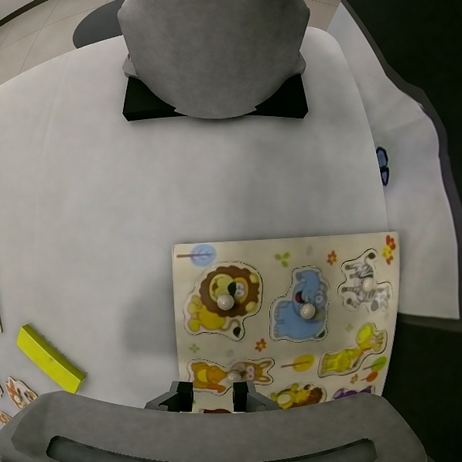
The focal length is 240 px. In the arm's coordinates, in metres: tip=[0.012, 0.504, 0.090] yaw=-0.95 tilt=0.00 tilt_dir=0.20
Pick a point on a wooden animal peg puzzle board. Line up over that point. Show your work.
Wooden animal peg puzzle board: pixel (333, 363)
Spot straight below the gripper: (213, 365)
Gap right in the image ≈ 0.117 m
Gap up in the image ≈ -0.011 m
Image right, in the arm's axes = (cos(yaw), sin(yaw)) = (cos(-0.95), sin(-0.95)) = (0.582, -0.813)
Image up, in the arm's axes = (-sin(yaw), cos(yaw)) = (0.813, 0.582)
Move = gap right × image right + gap up × image up = 0.117 × (0.582, -0.813) + (-0.011) × (0.813, 0.582) = (0.059, -0.102) m
Target = tip + move = (0.012, 0.504) + (0.059, -0.102) = (0.071, 0.402) m
Distance to move = √(0.059² + (-0.102)²) = 0.118 m
Lined up already (within 0.02 m)? 0.118 ≥ 0.02, so no
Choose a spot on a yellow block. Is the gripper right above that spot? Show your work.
Yellow block: pixel (57, 371)
Spot straight below the gripper: (213, 365)
Gap right in the image ≈ -0.161 m
Gap up in the image ≈ -0.027 m
Image right, in the arm's axes = (cos(yaw), sin(yaw)) = (cos(-0.95), sin(-0.95)) = (0.582, -0.813)
Image up, in the arm's axes = (-sin(yaw), cos(yaw)) = (0.813, 0.582)
Move = gap right × image right + gap up × image up = -0.161 × (0.582, -0.813) + (-0.027) × (0.813, 0.582) = (-0.116, 0.115) m
Target = tip + move = (0.012, 0.504) + (-0.116, 0.115) = (-0.104, 0.619) m
Distance to move = √((-0.116)² + 0.115²) = 0.163 m
Lined up (within 0.02 m)? 0.163 ≥ 0.02, so no
